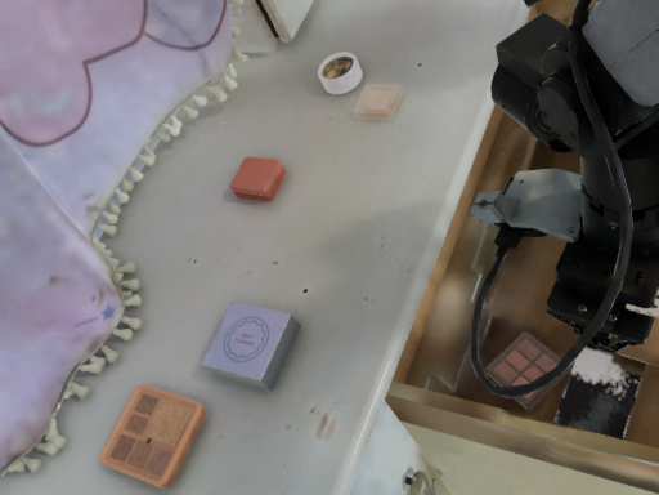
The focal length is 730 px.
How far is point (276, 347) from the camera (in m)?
0.607
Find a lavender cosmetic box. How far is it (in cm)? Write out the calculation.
Pixel: (245, 348)
Opposite edges: (235, 380), (267, 309)
Size in pixels = sqrt((267 - 235)^2 + (380 - 309)^2) = 78 px
Real size: about 6.6 cm
Depth = focal length * real size / size in pixels = 730 * 6.6 / 78 = 61.8 cm
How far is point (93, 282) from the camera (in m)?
0.673
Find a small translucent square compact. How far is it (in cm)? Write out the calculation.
Pixel: (381, 101)
Opposite edges: (358, 100), (398, 102)
Size in pixels = sqrt((398 - 358)^2 + (102 - 100)^2) = 40 px
Real size: about 4.4 cm
Depth = focal length * real size / size in pixels = 730 * 4.4 / 40 = 80.3 cm
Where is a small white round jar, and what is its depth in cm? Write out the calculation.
Pixel: (355, 70)
Opposite edges: (322, 82), (358, 63)
Size in pixels = sqrt((358 - 322)^2 + (82 - 63)^2) = 41 px
Real size: about 4.4 cm
Depth = focal length * real size / size in pixels = 730 * 4.4 / 41 = 78.3 cm
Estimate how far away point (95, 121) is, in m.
0.754
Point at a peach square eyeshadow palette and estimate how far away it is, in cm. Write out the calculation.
Pixel: (138, 435)
Opposite edges: (132, 476), (173, 394)
Size in pixels = sqrt((173 - 132)^2 + (476 - 394)^2) = 92 px
Real size: about 7.4 cm
Depth = focal length * real size / size in pixels = 730 * 7.4 / 92 = 58.7 cm
